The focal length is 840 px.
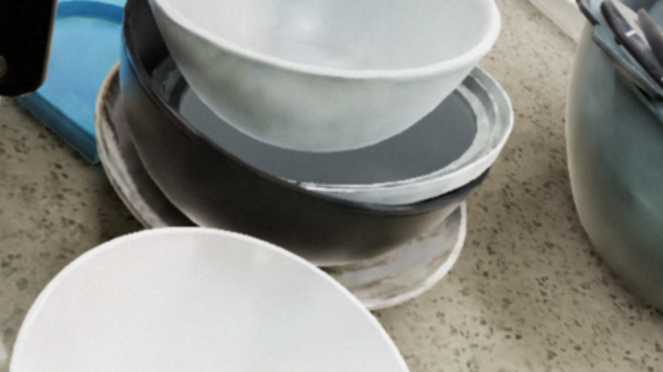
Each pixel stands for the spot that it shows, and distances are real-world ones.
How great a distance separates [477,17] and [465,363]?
152 millimetres

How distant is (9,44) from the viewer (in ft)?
0.389

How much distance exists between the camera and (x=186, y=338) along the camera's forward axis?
29.5 centimetres

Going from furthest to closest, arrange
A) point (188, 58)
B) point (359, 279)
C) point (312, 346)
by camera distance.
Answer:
1. point (359, 279)
2. point (188, 58)
3. point (312, 346)

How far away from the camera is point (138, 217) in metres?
0.318

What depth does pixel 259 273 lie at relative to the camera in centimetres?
29.5

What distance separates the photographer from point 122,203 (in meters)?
0.364

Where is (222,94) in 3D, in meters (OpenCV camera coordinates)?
(-0.042, -0.035, 0.320)

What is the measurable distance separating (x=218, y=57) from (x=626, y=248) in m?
0.248

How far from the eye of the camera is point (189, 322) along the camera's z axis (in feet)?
0.966

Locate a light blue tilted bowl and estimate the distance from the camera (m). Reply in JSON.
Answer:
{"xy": [378, 45], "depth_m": 0.409}

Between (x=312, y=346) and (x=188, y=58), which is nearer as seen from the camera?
(x=312, y=346)

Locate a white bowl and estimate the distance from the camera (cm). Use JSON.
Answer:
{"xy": [178, 360], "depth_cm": 29.5}

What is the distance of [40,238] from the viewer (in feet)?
1.095

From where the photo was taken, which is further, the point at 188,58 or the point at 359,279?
the point at 359,279

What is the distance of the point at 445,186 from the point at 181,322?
11.0 cm

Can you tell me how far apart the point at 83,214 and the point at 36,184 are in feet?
0.080

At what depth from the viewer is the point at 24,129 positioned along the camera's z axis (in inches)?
14.67

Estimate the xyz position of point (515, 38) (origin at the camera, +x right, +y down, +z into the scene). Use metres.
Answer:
(0.138, -0.111, 0.639)
